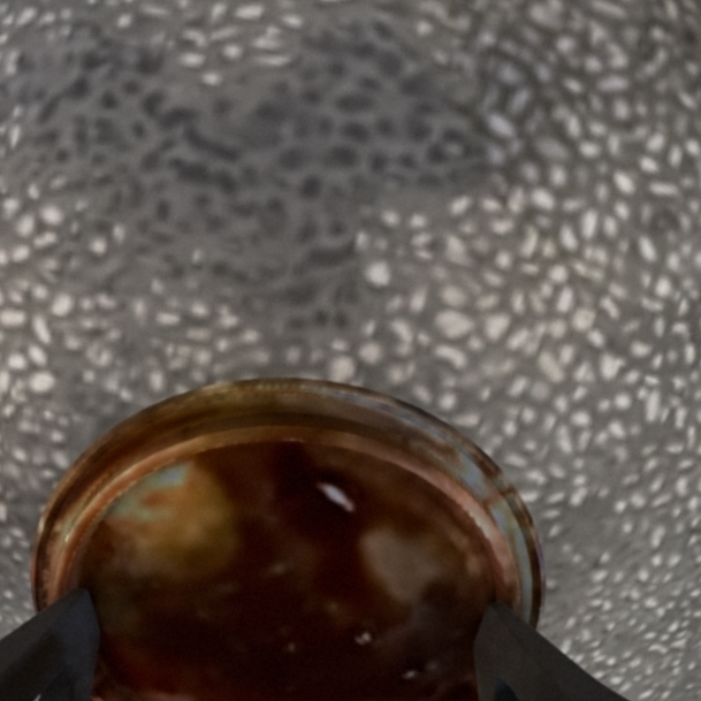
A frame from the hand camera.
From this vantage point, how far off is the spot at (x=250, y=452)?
Around 0.09 m
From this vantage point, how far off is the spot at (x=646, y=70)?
Around 0.14 m
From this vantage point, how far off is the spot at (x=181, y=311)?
Around 0.15 m
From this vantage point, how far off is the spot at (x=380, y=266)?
Around 0.15 m
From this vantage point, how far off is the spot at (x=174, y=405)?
Around 0.09 m
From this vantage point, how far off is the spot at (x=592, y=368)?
Around 0.16 m
